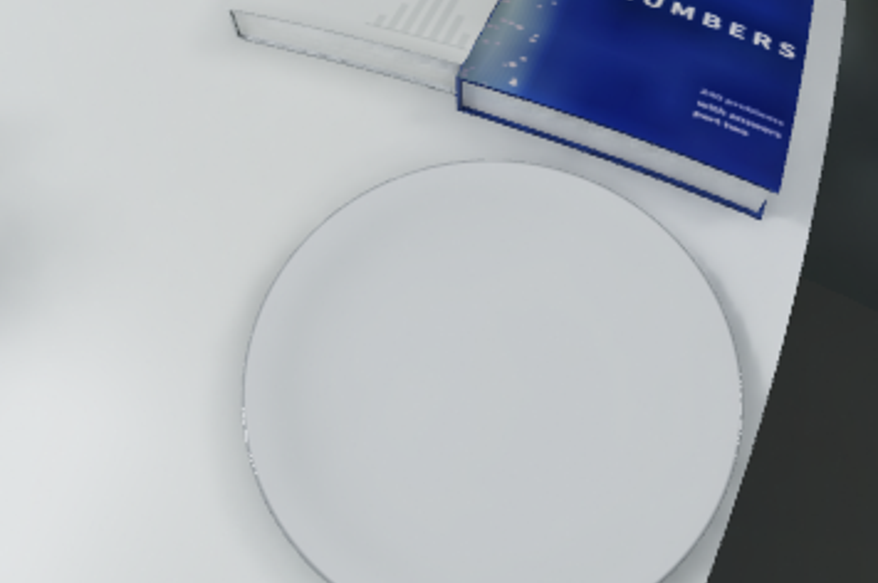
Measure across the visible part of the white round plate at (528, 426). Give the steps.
Physical size: about 28.4 cm
Opposite edges: (240, 402), (744, 402)
Apparent size = 744 - 240 = 504 px
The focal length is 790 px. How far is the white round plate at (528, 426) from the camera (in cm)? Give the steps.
Depth = focal length * physical size / apparent size = 790 * 28.4 / 504 = 44.5 cm
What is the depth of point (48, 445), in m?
0.469
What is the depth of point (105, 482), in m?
0.457
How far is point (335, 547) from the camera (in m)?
0.410
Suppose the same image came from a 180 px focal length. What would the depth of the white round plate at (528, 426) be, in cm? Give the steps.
Depth = focal length * physical size / apparent size = 180 * 28.4 / 504 = 10.1 cm
